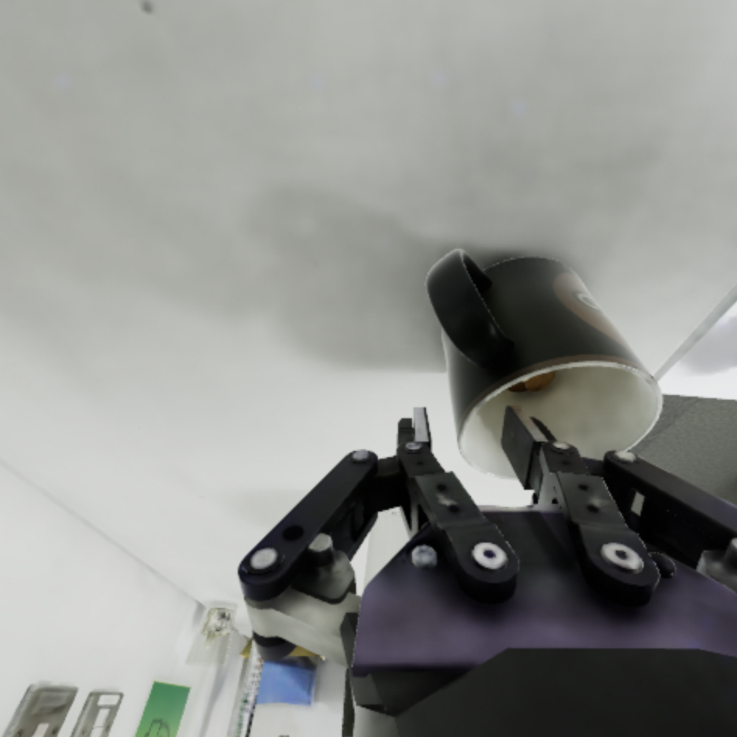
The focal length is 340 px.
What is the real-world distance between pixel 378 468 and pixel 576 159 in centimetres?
16.5

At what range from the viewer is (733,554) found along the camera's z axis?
0.225 feet

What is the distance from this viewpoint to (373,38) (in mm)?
147

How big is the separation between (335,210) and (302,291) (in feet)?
0.166

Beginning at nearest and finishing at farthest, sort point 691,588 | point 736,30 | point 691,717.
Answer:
point 691,717 → point 691,588 → point 736,30

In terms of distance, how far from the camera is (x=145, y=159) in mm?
179

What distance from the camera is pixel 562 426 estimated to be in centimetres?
19.6

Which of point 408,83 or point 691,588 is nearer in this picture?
point 691,588

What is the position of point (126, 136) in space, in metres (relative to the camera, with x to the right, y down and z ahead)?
(-0.103, -0.098, 0.174)

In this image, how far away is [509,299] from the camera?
0.168 meters

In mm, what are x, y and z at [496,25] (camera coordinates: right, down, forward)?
(49, -122, 141)

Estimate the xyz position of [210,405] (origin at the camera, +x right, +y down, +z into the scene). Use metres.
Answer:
(-0.126, 0.035, 0.291)

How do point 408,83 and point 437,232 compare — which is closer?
point 408,83

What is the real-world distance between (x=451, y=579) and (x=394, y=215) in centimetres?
16.9

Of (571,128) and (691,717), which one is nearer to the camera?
(691,717)

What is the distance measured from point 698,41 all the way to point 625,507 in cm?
17.5

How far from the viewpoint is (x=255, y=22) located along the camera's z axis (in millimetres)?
147

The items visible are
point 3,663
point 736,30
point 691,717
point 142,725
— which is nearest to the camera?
point 691,717

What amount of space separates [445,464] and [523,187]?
0.245 metres

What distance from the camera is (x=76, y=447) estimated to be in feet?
1.121

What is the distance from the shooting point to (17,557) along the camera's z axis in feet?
1.220

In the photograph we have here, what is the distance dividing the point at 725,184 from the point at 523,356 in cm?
13.7

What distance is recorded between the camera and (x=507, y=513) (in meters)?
0.083
